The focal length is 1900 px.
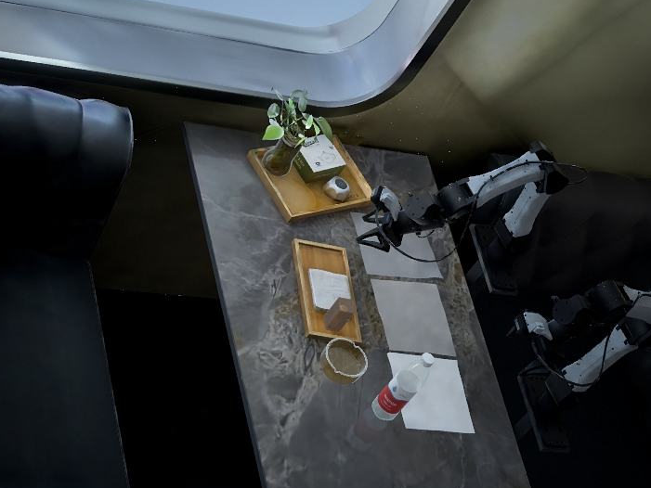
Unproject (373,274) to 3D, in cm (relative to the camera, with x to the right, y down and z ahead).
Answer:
(11.8, 7.4, 462.4)

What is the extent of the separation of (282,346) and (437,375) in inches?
16.07

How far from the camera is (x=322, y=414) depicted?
427.9cm

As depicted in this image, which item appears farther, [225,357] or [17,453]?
[225,357]

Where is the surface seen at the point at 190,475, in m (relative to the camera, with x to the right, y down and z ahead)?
(-0.350, 0.602, 4.928)

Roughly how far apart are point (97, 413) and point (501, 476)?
0.950 meters

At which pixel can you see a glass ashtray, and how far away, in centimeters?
(333, 363), 436.8 centimeters

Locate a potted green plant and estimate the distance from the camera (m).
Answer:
(291, 140), 4.592 m

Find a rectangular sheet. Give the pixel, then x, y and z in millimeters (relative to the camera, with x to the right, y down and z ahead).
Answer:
(398, 312), at (177, 165, 4581)

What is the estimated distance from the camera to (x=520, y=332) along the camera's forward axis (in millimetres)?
4119

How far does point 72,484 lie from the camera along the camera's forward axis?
422.3 centimetres

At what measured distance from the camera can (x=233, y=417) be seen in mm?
5070

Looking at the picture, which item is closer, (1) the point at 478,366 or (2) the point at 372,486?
(2) the point at 372,486

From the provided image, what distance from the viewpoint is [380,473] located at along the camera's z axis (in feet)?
13.940

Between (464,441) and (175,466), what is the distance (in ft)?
2.888

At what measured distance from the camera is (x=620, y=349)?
4348 mm

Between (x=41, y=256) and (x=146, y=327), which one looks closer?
(x=41, y=256)

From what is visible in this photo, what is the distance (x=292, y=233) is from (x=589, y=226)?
3.176 ft

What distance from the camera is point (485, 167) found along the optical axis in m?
5.005

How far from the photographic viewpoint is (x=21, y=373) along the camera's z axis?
14.216 feet

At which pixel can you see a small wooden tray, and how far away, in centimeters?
[313, 257], 455.2 centimeters
